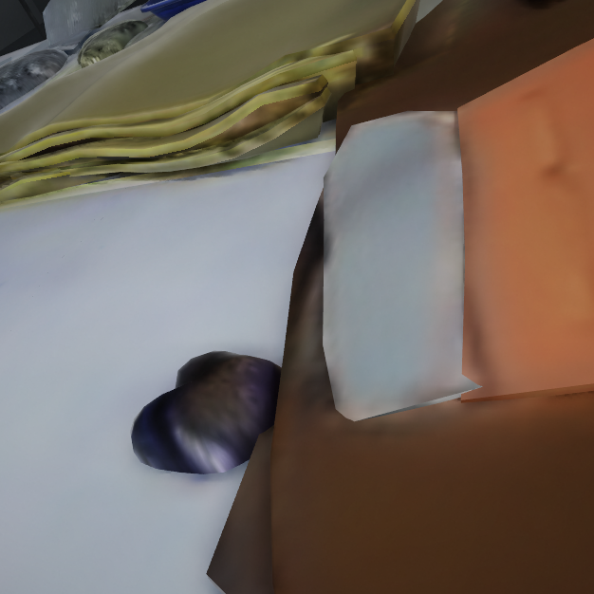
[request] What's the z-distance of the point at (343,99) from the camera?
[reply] About 39 cm
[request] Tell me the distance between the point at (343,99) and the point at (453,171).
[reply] About 15 cm
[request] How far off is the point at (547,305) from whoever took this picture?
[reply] About 19 cm
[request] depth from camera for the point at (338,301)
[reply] About 24 cm
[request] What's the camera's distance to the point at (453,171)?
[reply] About 27 cm
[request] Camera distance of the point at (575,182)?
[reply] About 23 cm
